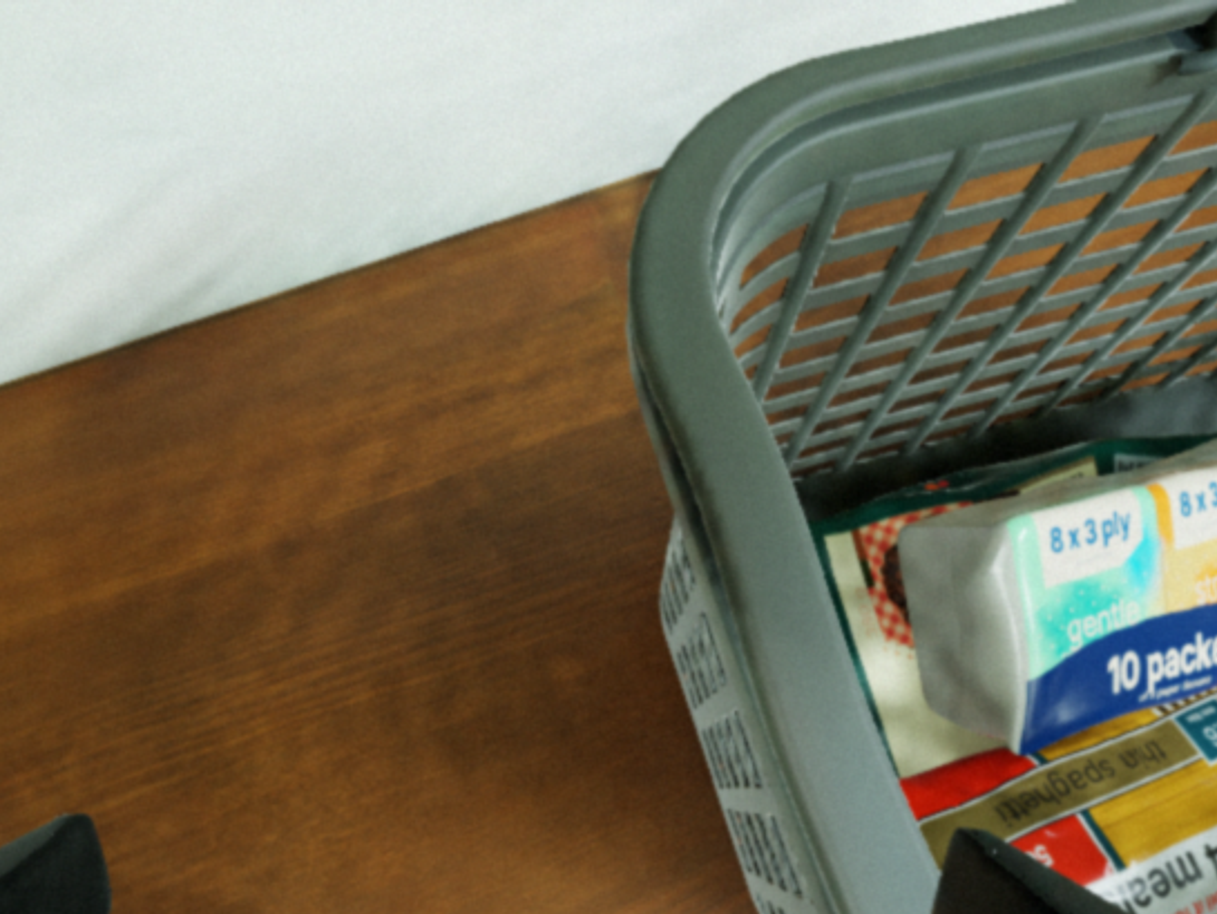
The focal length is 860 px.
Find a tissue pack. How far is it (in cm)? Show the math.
Location: (992, 613)
Endpoints: (1051, 482), (1114, 717)
Span in pixels = √((1114 − 1051)² + (717 − 482)²) = 243 px
Real span ≈ 7.9 cm
Depth = focal length × real span / span in pixels = 860 × 7.9 / 243 = 28.0 cm
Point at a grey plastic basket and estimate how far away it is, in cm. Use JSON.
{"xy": [818, 803], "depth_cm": 15.6}
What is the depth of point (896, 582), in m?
0.373
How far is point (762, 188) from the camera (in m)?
0.213
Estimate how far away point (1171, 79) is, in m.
0.230
